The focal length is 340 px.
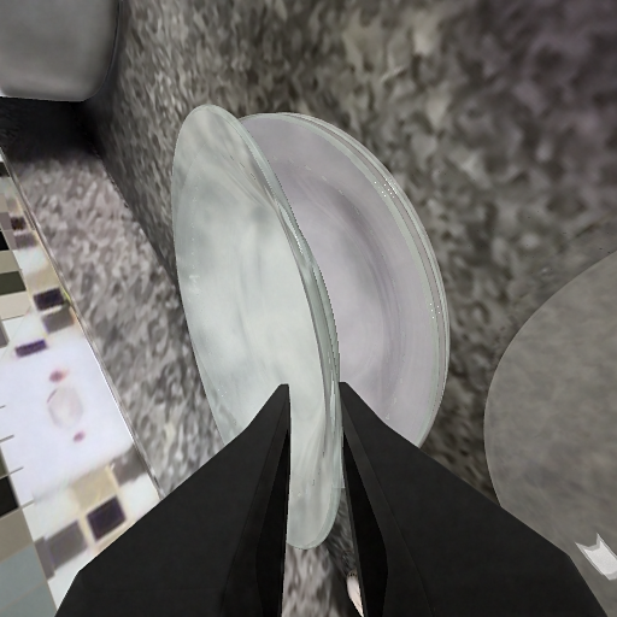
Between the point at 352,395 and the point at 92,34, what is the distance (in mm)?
425

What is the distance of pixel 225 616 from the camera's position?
0.038m

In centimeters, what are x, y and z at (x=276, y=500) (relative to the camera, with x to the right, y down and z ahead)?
(-0.9, 5.2, 9.1)

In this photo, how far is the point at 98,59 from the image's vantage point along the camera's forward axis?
34.6 centimetres

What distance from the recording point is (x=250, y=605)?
50mm

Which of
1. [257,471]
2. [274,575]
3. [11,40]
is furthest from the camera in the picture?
[11,40]

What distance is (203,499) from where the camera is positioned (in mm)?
53

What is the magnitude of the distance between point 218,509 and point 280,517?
0.149ft

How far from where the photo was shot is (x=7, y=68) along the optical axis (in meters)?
0.319

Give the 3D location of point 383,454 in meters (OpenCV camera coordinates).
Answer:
(0.014, 0.028, 0.065)

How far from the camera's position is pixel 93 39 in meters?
0.326

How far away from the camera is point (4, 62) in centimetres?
31.2

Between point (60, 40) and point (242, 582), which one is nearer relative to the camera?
point (242, 582)

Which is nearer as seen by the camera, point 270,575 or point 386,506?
point 386,506

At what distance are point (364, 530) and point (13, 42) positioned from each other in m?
0.455

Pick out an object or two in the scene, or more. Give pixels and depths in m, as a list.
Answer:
- glass plate [291, 339]: 0.186 m

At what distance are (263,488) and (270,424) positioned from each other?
0.064 ft

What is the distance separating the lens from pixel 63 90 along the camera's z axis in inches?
14.70
